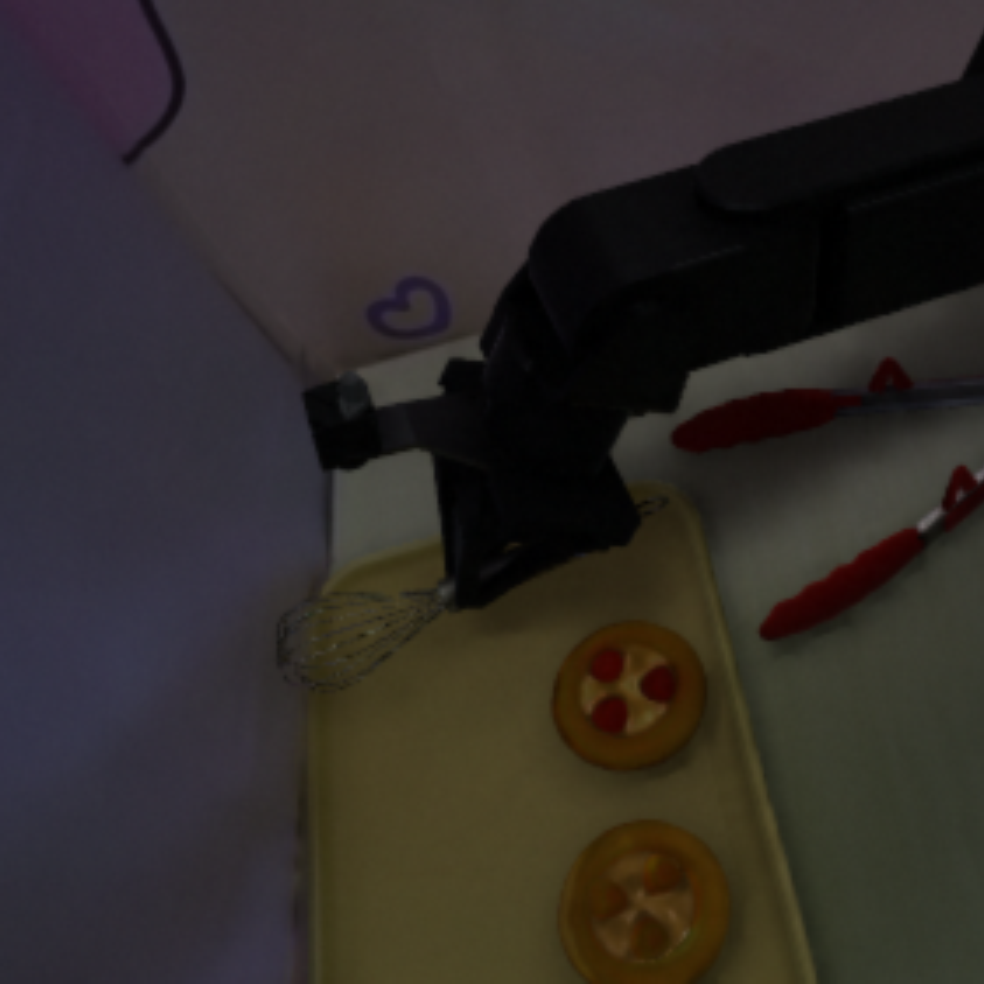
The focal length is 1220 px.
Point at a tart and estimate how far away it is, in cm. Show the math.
Pixel: (614, 726)
Opposite edges: (604, 769), (653, 623)
Size in pixels = √((653 - 604)² + (769 - 623)²) = 154 px
Physical size ≈ 7.2 cm
Distance = focal length · physical size / size in pixels = 1220 · 7.2 / 154 = 57.0 cm
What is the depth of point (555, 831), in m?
0.557
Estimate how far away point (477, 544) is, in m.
0.523
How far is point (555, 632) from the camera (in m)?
0.617
